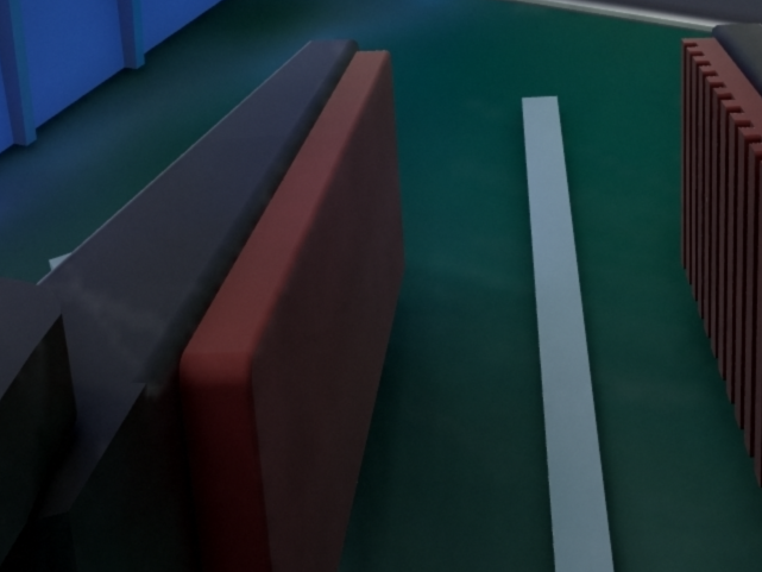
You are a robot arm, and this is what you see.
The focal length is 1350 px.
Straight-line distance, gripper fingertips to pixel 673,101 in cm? approx. 5.0 centimetres
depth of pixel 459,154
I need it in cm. approx. 16.0 centimetres
